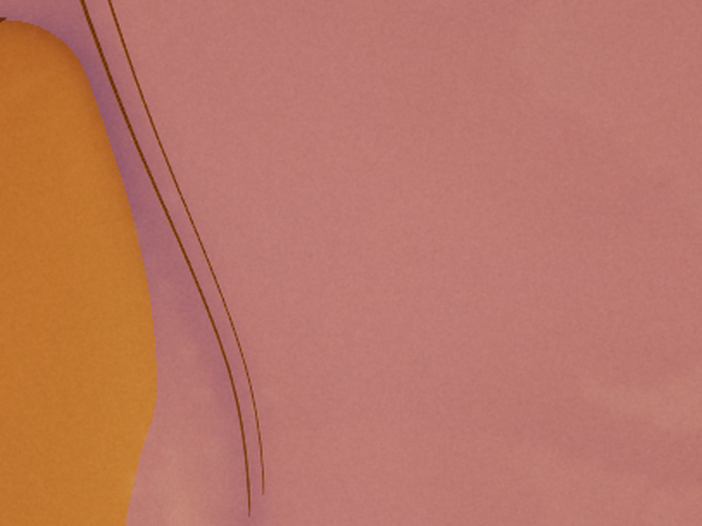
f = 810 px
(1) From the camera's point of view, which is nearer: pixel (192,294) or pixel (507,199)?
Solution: pixel (507,199)
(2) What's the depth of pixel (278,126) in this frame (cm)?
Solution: 20.7
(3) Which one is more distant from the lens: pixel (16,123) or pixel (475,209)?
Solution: pixel (475,209)
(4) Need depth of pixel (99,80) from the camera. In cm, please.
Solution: 19.9
